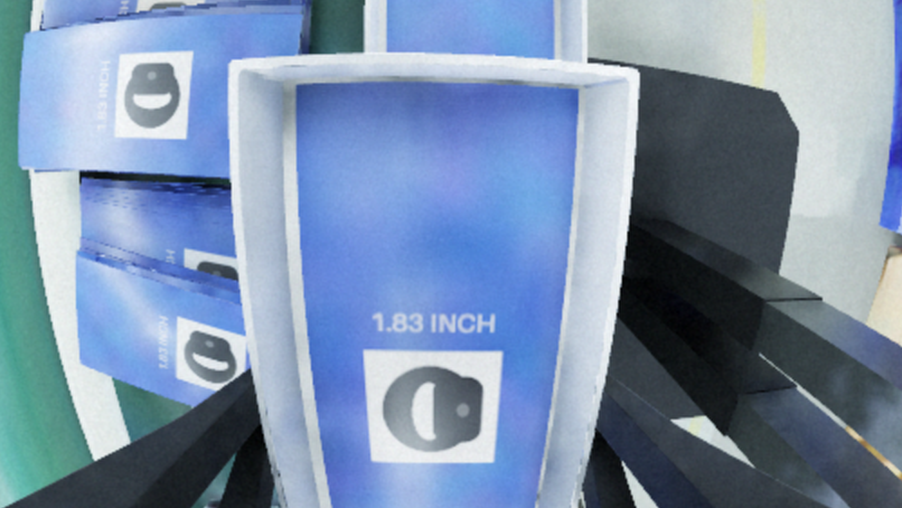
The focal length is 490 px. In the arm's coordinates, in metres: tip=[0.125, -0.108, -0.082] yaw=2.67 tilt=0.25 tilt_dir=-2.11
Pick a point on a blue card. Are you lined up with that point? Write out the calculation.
Blue card: pixel (487, 246)
Where the gripper would land: (428, 371)
Offset right in the picture ≈ 0.012 m
Offset up in the picture ≈ 0.031 m
Picture right, in the arm's axes = (cos(yaw), sin(yaw)) = (cos(2.67), sin(2.67)) = (-0.891, 0.454)
Picture up, in the arm's axes = (-sin(yaw), cos(yaw)) = (-0.454, -0.891)
Move = offset right × picture right + offset up × picture up = 0.012 × (-0.891, 0.454) + 0.031 × (-0.454, -0.891) = (-0.025, -0.022) m
Goal = tip + move = (0.125, -0.108) + (-0.025, -0.022) = (0.100, -0.130) m
Length of the move = √((-0.025)² + (-0.022)²) = 0.033 m
Lined up (within 0.02 m)? 0.033 ≥ 0.02, so no
